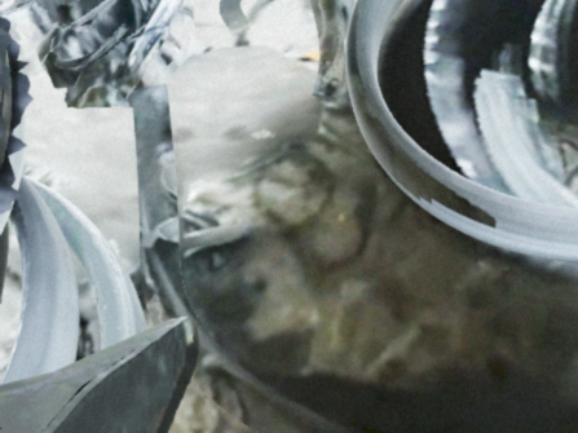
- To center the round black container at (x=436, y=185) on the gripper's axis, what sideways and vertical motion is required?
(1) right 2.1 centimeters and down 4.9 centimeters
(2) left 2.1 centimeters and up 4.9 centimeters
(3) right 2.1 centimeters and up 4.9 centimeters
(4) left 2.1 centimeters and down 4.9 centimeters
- 4
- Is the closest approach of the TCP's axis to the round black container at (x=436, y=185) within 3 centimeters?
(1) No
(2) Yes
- 1
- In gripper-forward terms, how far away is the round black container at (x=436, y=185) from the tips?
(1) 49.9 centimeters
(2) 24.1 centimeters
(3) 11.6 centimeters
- 2
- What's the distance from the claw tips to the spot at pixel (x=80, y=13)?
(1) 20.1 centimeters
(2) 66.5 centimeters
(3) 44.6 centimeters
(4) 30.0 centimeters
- 3
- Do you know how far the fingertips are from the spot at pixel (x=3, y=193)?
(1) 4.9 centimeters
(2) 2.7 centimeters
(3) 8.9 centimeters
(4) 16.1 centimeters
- 4
